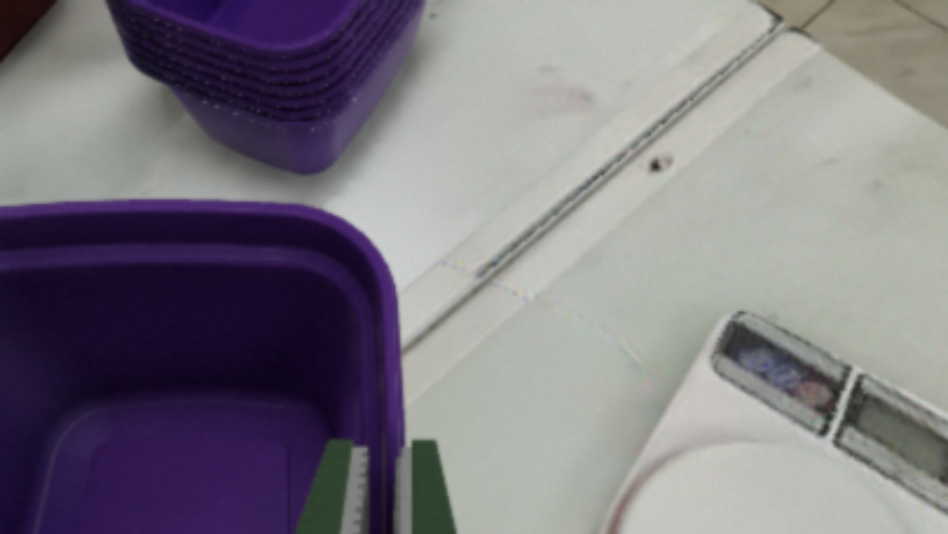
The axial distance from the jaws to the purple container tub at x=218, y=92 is 274 mm.
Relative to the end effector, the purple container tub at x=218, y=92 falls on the left.
